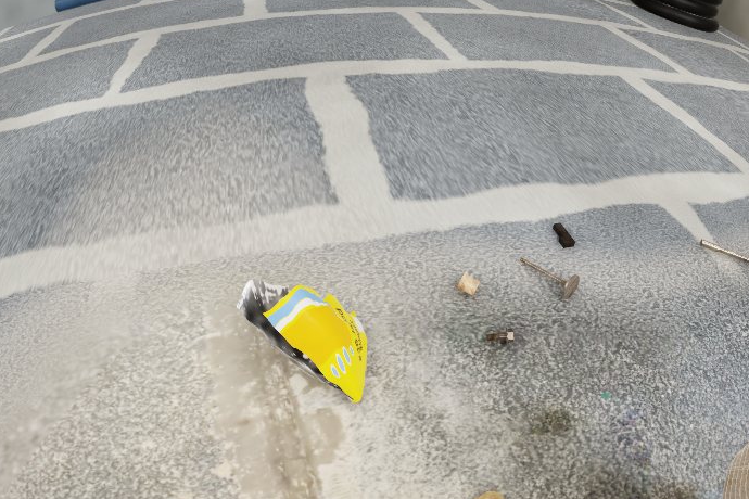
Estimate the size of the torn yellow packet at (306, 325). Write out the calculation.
Physical size ≈ 14.4 cm
Edge pixels: (247, 283), (365, 367)
Size in the image = √((365 − 247)² + (367 − 283)²) = 145 px
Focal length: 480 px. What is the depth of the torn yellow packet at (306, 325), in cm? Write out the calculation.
Depth = focal length × physical size / size in the image = 480 × 14.4 / 145 = 47.7 cm
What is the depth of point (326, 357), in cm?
43.5
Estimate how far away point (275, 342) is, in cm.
45.3
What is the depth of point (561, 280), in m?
0.587
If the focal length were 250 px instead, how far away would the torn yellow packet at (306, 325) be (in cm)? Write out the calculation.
Depth = focal length × physical size / size in the image = 250 × 14.4 / 145 = 24.8 cm
